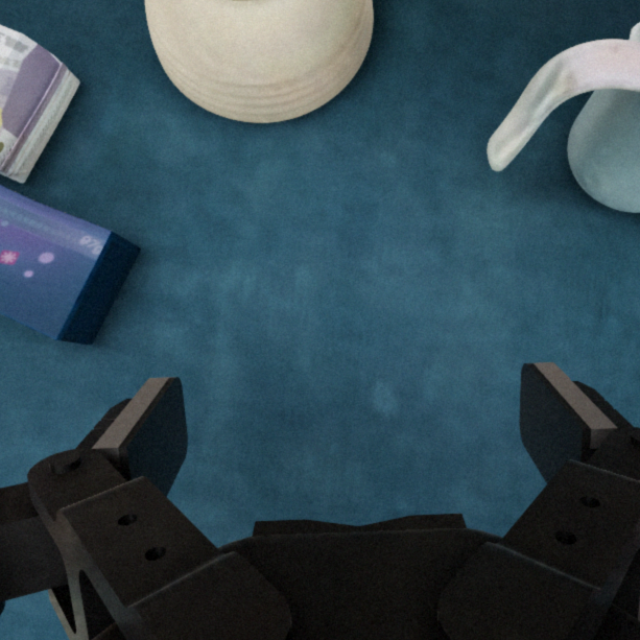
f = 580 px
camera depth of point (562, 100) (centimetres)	20
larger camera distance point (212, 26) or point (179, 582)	point (212, 26)
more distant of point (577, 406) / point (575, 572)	point (577, 406)
